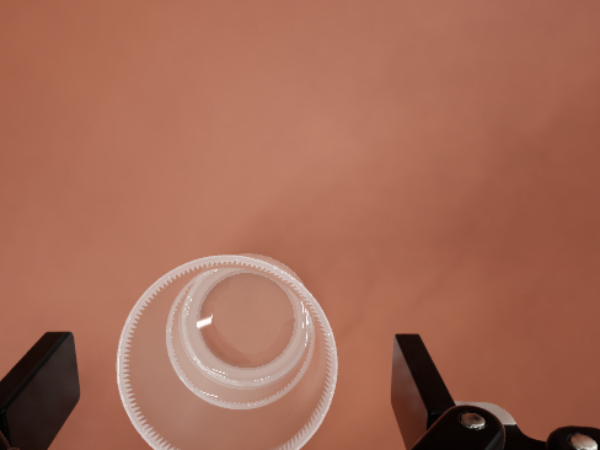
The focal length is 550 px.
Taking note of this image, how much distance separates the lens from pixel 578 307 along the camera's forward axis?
22.0 cm

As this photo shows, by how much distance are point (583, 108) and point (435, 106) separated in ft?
0.194

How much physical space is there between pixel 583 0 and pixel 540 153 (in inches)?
2.49

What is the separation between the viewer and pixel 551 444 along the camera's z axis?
0.101m

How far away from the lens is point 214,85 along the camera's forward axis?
0.217m

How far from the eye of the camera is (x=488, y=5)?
8.64 inches

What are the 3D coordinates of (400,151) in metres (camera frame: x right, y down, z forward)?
(0.040, -0.029, 0.219)

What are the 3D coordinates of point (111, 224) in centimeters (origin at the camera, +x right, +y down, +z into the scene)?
(-7.4, 0.0, 21.6)

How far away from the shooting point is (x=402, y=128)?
219 mm

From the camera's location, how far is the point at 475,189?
219mm

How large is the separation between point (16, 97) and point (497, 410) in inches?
7.99

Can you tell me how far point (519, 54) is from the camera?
220mm

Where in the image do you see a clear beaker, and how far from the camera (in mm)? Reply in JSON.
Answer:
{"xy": [210, 325], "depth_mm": 188}

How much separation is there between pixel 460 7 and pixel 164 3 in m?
0.118

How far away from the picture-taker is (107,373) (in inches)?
8.51
